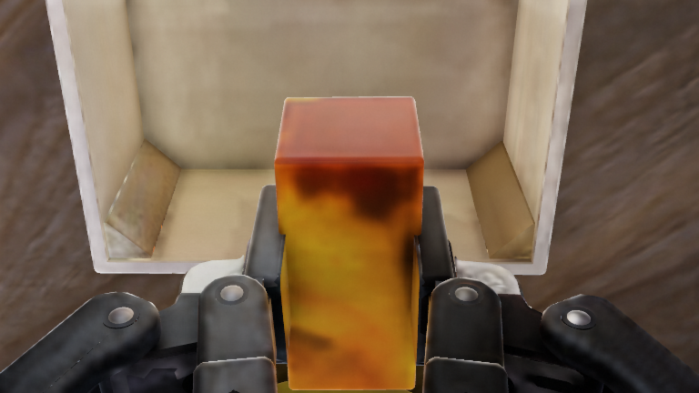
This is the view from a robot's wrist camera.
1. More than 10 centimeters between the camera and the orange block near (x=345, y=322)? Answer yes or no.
yes
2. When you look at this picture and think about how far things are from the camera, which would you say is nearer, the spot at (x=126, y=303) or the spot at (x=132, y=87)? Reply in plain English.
Closer: the spot at (x=126, y=303)
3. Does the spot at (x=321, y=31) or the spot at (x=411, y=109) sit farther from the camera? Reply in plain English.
My answer is the spot at (x=321, y=31).
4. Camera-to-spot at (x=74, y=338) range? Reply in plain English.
The camera is 13.4 centimeters from the spot at (x=74, y=338).
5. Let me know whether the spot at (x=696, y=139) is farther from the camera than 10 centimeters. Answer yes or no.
yes
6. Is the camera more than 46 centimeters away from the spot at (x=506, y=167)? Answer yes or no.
no
